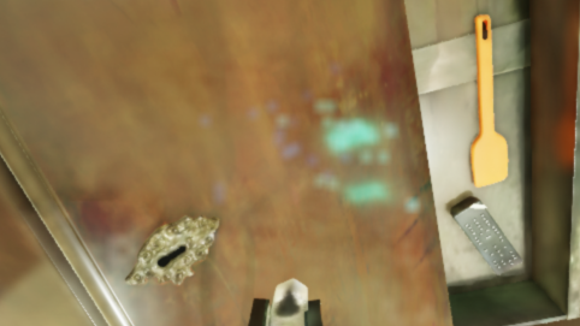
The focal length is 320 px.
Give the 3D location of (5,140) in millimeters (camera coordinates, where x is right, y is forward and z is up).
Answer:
(-120, 137, 10)

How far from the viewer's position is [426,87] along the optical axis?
1.549 feet

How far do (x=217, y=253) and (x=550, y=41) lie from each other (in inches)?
19.36

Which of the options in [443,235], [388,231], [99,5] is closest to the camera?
[99,5]

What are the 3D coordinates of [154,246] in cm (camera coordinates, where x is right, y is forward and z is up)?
(-7.4, 17.9, -4.5)

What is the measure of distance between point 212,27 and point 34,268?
15.7 cm

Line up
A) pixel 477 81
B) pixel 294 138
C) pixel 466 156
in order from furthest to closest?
pixel 466 156 > pixel 477 81 > pixel 294 138

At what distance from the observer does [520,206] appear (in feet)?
1.797

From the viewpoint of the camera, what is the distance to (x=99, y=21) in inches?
5.99

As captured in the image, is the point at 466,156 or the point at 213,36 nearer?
the point at 213,36

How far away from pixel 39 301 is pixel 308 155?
0.182 meters

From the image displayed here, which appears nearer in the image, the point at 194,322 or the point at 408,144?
the point at 194,322

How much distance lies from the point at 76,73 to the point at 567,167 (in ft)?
1.874

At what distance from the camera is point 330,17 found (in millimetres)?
250

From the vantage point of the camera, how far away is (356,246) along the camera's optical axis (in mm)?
301

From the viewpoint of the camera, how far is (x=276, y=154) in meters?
0.229

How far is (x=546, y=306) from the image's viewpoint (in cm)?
55.3

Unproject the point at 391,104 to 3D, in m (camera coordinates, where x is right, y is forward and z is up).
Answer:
(0.103, 0.316, 0.060)

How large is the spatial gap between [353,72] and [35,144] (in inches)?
8.83

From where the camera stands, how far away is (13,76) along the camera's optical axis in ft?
0.444

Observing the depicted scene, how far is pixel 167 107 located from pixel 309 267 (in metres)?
0.167

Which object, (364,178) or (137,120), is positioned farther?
(364,178)

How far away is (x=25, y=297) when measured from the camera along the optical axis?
167 mm
